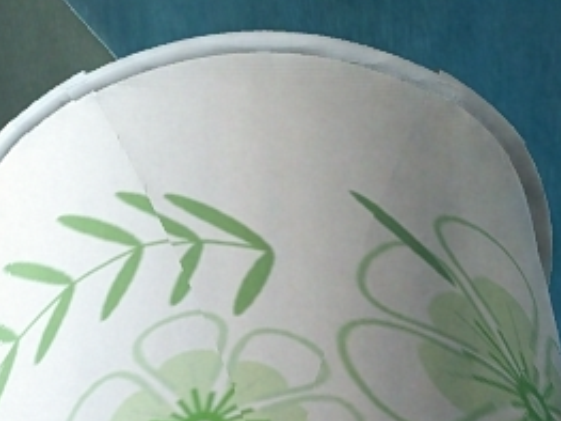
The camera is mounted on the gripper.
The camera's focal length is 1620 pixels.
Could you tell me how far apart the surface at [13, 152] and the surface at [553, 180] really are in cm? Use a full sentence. Going straight from the surface at [13, 152] to the surface at [553, 180] covers 28.1 centimeters.
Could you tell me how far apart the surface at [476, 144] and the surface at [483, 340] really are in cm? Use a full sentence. Going straight from the surface at [476, 144] to the surface at [483, 340] covers 3.6 centimeters.
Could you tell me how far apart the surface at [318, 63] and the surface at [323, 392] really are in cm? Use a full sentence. Going straight from the surface at [318, 63] to the surface at [323, 392] covers 5.3 centimeters.
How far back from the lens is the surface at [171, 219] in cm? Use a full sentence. The distance between the lens and the surface at [171, 219] is 14.0 centimeters.
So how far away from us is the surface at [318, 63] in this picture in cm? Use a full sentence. From the lens, the surface at [318, 63] is about 16.4 centimeters away.
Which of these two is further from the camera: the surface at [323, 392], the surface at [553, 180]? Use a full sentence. In this photo, of the surface at [323, 392] and the surface at [553, 180], the more distant one is the surface at [553, 180].
